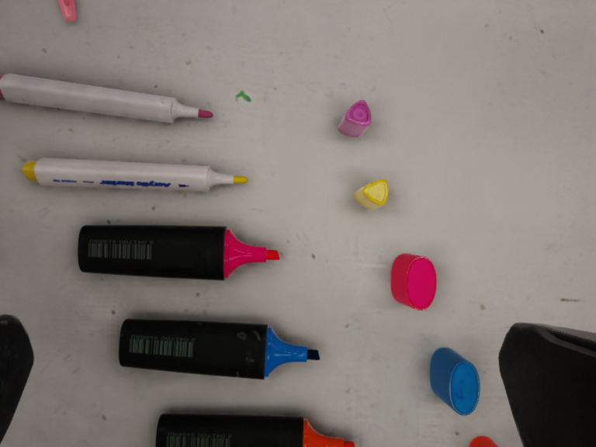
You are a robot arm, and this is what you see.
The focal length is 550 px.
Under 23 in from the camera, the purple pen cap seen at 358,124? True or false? true
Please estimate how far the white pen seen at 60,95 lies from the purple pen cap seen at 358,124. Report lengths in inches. 5.9 in
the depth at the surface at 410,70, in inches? 11.7 in
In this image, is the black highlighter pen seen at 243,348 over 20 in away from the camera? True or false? false
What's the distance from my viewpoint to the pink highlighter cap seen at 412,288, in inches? 10.3 in
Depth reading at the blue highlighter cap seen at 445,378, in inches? 10.6 in
